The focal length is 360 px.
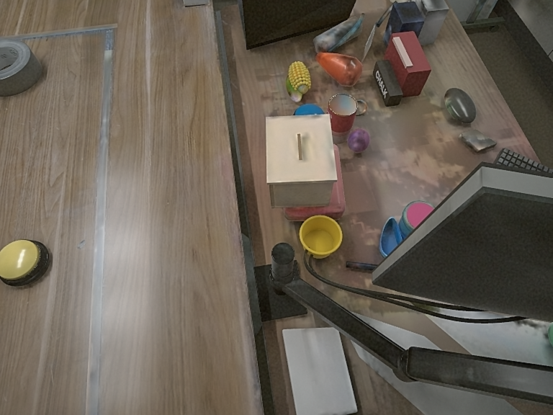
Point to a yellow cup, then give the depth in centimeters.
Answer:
[315, 235], 78.0 centimeters

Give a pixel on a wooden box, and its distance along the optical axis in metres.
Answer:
(296, 184), 0.669 metres

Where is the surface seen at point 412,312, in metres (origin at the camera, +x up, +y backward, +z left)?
(-0.204, -0.710, -0.266)

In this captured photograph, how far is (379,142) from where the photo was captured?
2.946ft

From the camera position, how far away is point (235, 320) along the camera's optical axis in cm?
62.6

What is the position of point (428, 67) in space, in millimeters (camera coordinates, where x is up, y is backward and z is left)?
(343, -895, -373)

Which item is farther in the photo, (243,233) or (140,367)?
(243,233)

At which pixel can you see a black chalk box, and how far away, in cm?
(394,89), 92.5 cm

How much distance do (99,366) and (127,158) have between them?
0.410 meters

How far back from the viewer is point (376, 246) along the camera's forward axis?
772mm

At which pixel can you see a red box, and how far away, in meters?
(414, 70), 0.891 meters

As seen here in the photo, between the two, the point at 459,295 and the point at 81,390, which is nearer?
the point at 459,295

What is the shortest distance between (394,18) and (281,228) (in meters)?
0.656

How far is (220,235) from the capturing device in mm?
699

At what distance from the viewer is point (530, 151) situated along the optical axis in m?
0.886

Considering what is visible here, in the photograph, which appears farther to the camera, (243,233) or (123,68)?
(243,233)

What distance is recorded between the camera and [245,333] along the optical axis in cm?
61.7

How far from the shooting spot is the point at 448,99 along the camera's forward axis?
0.925 m

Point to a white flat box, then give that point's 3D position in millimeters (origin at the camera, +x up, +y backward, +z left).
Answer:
(326, 373), at (-292, -642, -88)

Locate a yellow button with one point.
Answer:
(26, 260)

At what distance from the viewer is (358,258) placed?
0.761 meters

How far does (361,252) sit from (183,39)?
27.73 inches

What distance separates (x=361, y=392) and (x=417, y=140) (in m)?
0.589
